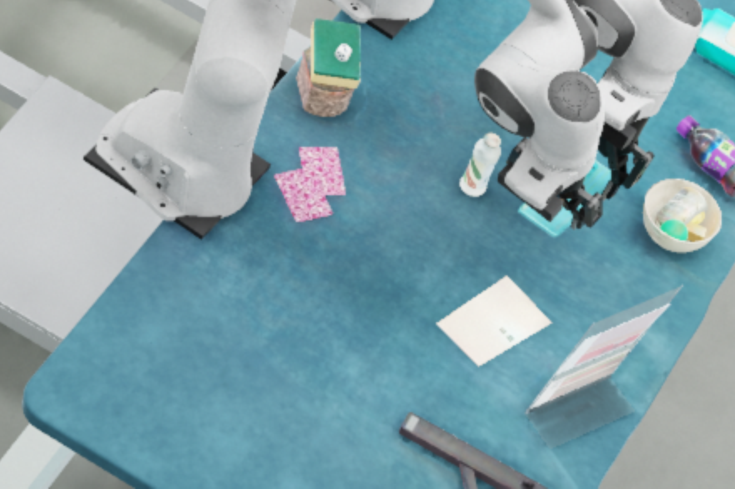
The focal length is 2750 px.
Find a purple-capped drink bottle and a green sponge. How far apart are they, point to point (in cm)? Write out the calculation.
Purple-capped drink bottle: at (704, 151), depth ≈ 402.9 cm
Green sponge: at (324, 60), depth ≈ 388.8 cm
Offset in the image plane ≈ 56.8 cm
Depth offset = 402.9 - 388.8 = 14.1 cm
Total distance = √(offset in the image plane² + depth offset²) = √(56.8² + 14.1²) = 58.5 cm
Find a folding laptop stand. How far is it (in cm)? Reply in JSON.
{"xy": [503, 478], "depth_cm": 361.0}
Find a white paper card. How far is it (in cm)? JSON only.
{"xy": [510, 312], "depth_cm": 380.7}
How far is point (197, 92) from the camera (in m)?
3.626
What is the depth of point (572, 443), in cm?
369.2
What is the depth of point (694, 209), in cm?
394.5
